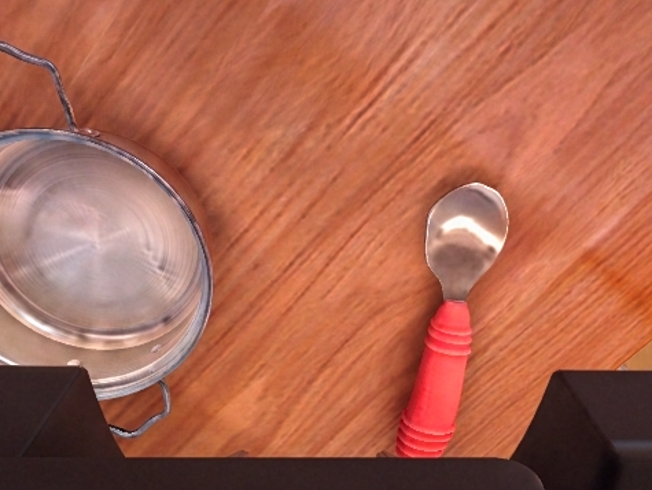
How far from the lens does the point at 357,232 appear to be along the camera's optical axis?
0.207m

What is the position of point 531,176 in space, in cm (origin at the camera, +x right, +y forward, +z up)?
(7.8, 20.0, 2.6)

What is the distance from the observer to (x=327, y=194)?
200 millimetres

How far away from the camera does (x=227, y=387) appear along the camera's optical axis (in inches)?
9.18

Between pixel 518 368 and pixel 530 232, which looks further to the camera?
pixel 518 368

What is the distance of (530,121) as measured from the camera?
19.2cm

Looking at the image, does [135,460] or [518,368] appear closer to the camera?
[135,460]

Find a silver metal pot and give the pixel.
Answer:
(142,287)

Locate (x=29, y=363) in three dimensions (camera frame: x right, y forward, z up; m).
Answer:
(-0.110, 0.198, -0.043)

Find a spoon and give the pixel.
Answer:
(426, 426)

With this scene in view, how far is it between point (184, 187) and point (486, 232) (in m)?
0.115

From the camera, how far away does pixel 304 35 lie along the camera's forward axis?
17.8 cm

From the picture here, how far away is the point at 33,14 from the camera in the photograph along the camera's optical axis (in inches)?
6.81

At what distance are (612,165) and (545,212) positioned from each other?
0.097 ft

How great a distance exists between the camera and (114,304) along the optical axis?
8.44 inches

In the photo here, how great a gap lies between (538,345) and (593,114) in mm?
98

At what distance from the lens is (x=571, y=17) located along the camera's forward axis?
17.8cm

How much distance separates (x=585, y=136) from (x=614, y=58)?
0.028 metres
